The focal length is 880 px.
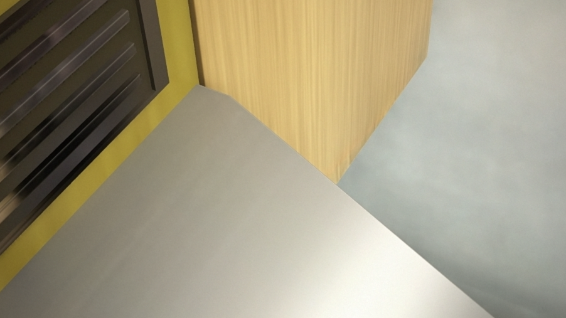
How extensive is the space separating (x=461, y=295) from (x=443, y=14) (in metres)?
0.603

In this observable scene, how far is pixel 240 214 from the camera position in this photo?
570 mm

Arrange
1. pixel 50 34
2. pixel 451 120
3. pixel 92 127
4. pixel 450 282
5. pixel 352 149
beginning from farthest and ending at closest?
pixel 451 120 → pixel 352 149 → pixel 450 282 → pixel 92 127 → pixel 50 34

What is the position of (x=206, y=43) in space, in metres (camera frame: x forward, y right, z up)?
(0.604, -0.052, 0.079)

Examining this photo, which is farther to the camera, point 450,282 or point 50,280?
point 450,282

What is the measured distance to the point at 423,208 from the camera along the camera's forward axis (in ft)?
4.645

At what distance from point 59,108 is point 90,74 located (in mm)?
29

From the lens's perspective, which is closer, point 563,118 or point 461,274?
point 563,118

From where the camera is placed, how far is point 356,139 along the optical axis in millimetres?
967

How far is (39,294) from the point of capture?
19.55 inches

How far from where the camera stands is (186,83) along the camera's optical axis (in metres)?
0.605

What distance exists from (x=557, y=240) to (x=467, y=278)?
209mm

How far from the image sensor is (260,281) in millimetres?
555

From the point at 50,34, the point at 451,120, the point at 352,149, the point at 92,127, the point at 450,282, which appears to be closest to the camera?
the point at 50,34

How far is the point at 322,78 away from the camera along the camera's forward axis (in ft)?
2.675

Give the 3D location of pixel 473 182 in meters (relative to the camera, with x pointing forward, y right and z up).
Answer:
(1.320, 0.286, -0.036)

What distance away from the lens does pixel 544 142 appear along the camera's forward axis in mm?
1200

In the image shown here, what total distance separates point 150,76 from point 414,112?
789 millimetres

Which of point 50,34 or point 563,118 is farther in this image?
point 563,118

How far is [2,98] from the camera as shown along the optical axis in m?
0.434

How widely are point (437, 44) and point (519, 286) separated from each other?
47.0 cm

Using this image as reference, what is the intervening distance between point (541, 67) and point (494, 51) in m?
0.062

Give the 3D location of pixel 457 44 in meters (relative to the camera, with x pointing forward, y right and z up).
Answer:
(1.163, 0.231, 0.152)
